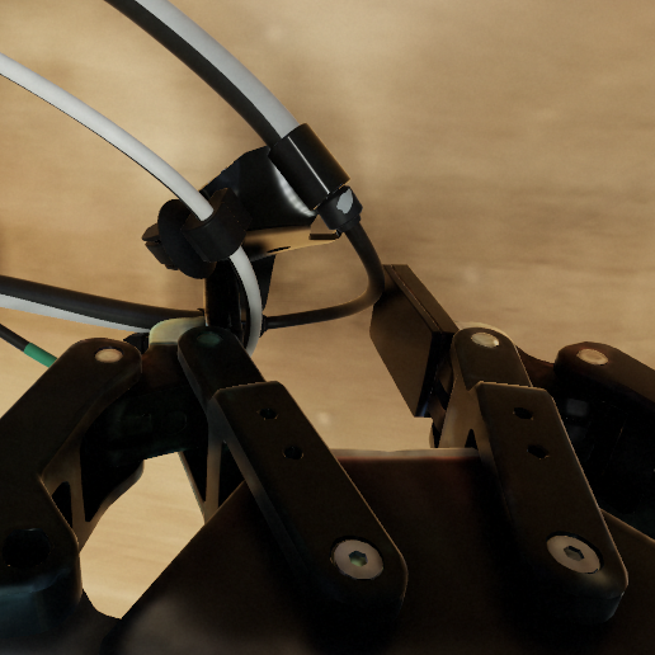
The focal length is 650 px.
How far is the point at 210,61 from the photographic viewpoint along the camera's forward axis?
133 millimetres

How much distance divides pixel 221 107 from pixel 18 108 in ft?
0.217

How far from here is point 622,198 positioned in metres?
0.190

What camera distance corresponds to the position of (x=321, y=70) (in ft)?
0.588

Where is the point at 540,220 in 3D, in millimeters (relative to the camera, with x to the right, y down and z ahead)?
(57, -30, 195)

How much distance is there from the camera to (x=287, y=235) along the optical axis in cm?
15.1

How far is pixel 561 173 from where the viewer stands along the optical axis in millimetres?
188

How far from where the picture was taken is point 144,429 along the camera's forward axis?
0.386 ft

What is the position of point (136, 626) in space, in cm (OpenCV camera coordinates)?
(-2.1, 3.3, 7.0)

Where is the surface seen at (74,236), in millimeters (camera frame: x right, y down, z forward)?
(-88, -31, 213)

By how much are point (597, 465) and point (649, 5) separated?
0.108 metres

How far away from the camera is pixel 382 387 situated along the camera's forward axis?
0.231 meters

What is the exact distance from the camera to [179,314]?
0.181 m

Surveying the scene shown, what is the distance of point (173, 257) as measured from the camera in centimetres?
13.1

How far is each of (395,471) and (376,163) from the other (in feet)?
0.376
